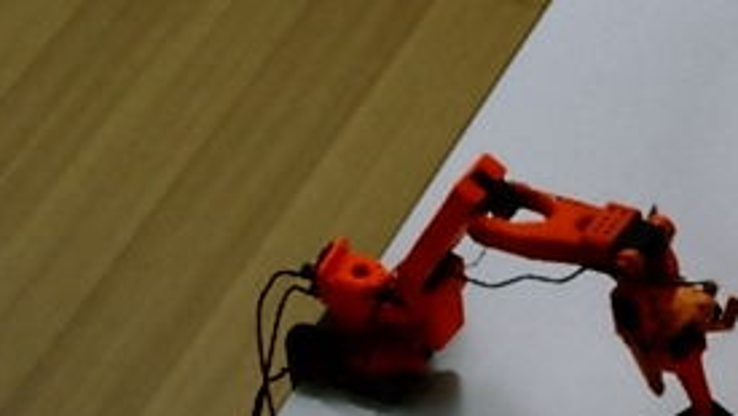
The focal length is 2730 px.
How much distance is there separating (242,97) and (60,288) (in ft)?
1.392

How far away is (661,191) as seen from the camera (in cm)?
249.6

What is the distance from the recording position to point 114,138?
12.390 ft

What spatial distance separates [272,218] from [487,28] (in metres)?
0.468

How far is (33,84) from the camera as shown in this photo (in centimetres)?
388.2

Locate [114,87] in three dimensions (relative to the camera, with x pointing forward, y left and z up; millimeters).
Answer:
(3858, 362, 171)

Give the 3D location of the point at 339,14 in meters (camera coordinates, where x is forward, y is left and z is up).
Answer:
(3.925, 0.042, 0.278)

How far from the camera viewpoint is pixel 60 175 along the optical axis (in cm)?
373.0

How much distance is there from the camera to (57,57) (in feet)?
12.865

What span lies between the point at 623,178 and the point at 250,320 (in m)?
1.057

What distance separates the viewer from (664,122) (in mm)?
2565

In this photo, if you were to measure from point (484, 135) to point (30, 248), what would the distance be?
3.925 ft

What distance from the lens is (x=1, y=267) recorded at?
3.607 m

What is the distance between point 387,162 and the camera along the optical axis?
3680 mm

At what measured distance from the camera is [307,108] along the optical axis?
377.9cm

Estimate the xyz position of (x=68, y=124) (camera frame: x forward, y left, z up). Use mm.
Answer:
(3808, 421, 117)
